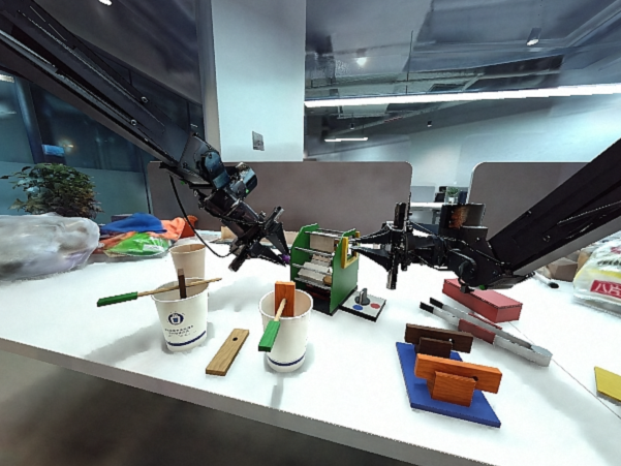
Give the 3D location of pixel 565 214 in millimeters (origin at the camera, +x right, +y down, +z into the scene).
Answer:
(242, -18, 201)

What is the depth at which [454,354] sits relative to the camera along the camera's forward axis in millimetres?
298

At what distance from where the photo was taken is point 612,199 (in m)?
0.17

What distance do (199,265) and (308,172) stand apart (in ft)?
1.80

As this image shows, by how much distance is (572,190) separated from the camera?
194 millimetres

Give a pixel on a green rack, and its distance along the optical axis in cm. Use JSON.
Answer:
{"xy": [345, 298], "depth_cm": 43.4}

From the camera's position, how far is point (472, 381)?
8.65 inches

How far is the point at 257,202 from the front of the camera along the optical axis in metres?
0.92

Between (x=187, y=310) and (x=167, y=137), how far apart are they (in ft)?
0.77

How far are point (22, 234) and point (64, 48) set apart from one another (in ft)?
1.84

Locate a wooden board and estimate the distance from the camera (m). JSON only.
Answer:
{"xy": [221, 369], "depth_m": 0.260}

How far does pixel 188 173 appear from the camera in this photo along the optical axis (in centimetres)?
30.2

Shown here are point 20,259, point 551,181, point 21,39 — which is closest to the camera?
point 21,39

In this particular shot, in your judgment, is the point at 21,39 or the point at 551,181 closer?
the point at 21,39

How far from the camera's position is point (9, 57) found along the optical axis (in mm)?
163

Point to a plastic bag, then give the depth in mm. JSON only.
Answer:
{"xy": [44, 238], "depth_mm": 492}

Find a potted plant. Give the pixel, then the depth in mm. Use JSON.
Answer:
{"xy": [49, 192], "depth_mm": 626}

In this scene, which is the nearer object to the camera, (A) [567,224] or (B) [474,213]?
(A) [567,224]

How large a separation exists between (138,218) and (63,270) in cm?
25.3

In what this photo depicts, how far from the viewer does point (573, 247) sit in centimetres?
21.1

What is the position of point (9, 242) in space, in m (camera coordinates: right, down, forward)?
(-0.680, 0.019, 0.455)
